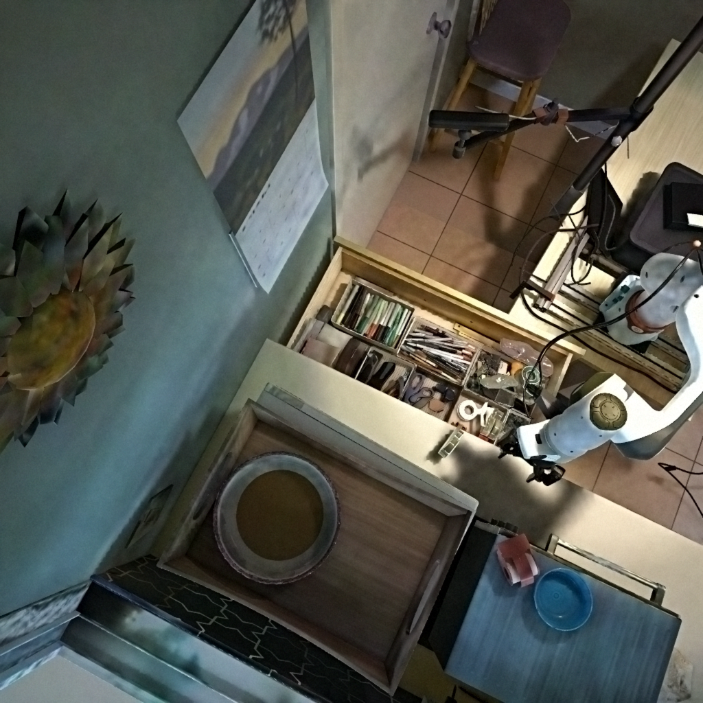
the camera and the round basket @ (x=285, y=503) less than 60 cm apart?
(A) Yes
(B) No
B
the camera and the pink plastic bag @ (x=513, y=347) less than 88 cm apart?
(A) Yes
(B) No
B
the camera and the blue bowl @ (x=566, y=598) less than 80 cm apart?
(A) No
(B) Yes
A
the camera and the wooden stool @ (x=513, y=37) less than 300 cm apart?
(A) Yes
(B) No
A
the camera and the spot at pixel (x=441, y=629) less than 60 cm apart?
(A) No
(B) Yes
A
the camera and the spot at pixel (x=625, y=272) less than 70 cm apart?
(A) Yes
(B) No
B
